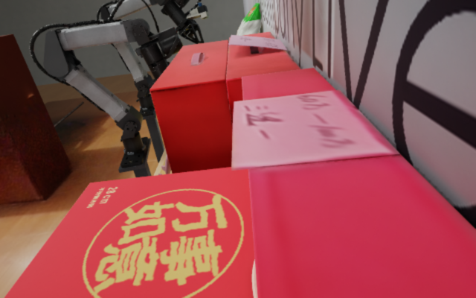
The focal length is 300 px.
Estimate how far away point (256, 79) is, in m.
0.35
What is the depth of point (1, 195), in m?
2.15
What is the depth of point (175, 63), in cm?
60.5
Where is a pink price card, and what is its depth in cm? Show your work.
Pixel: (272, 124)
Opposite edges: (232, 135), (370, 122)
Apparent span = sqrt((370 - 232)^2 + (135 - 122)^2) = 139 px
True span ≈ 9.8 cm
Distance = focal length * true span / apparent span = 300 * 9.8 / 139 = 21.2 cm
